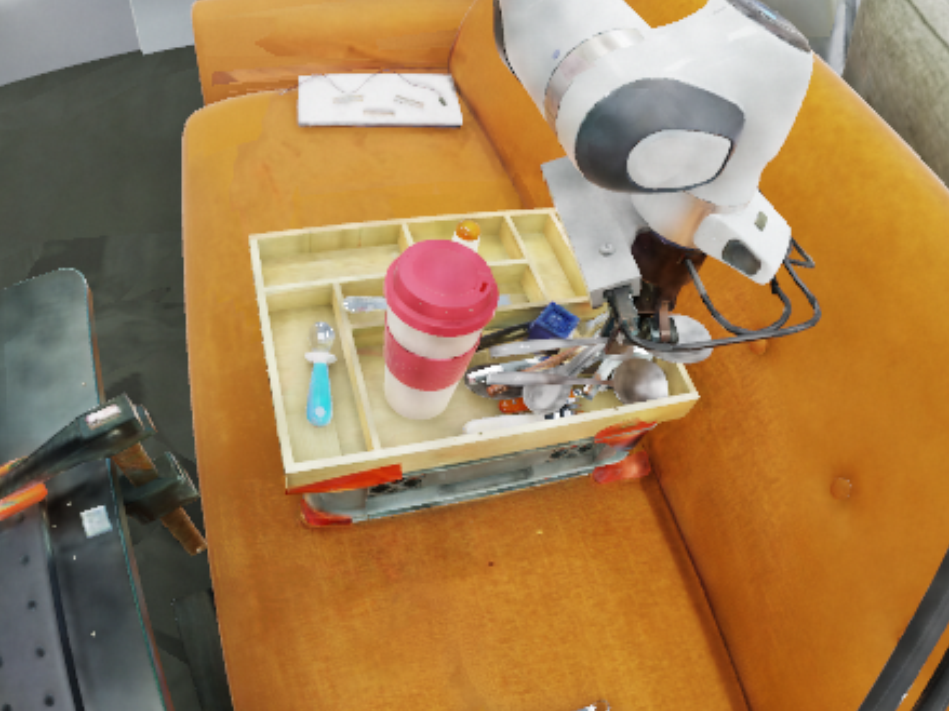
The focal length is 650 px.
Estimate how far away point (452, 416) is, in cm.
65.5
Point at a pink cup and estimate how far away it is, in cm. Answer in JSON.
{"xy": [431, 374], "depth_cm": 56.6}
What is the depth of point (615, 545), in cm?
71.3
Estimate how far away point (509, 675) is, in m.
0.623
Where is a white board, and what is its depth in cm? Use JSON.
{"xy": [411, 96], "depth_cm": 115.9}
